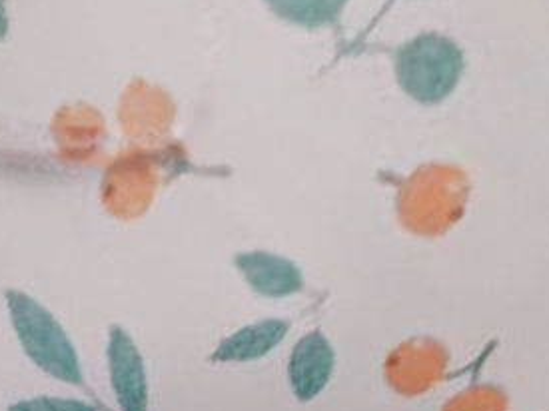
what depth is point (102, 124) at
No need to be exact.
7 inches
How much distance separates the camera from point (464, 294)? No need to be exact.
8 inches
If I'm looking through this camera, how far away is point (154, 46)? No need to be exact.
7 inches
